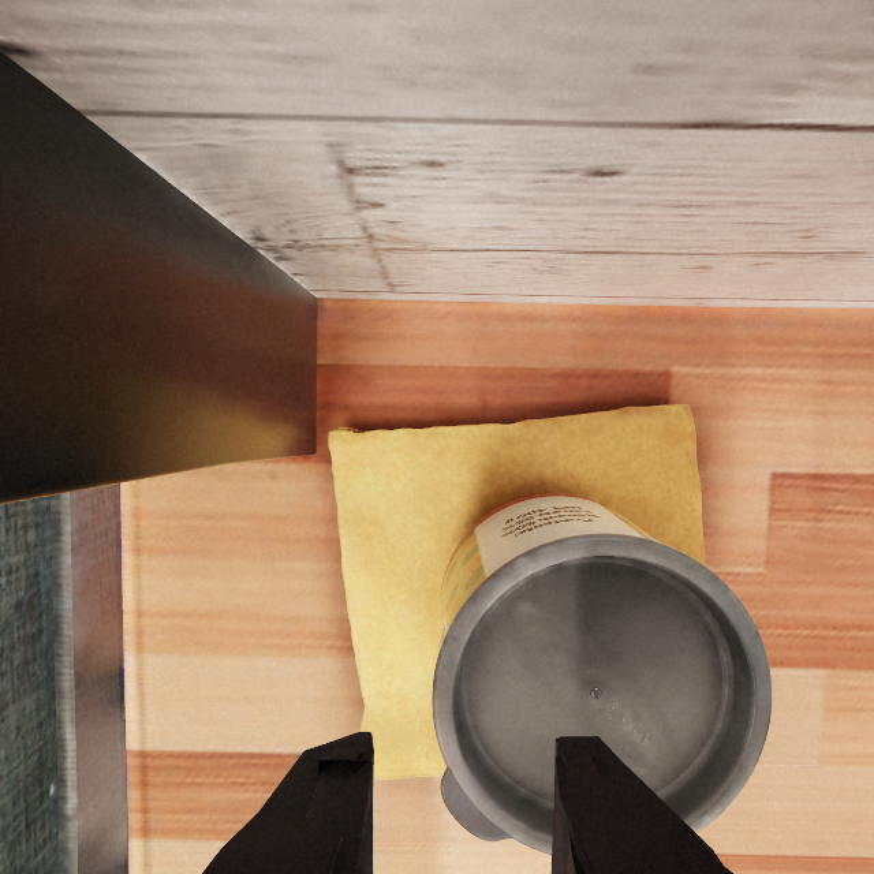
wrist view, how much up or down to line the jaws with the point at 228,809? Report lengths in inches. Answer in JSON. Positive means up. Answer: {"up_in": -2.6}
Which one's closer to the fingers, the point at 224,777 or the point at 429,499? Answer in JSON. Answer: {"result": "point at 429,499"}
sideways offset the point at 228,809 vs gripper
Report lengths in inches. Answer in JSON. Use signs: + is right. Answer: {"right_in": -2.7}
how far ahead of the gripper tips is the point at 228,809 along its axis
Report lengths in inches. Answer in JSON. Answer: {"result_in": 3.5}
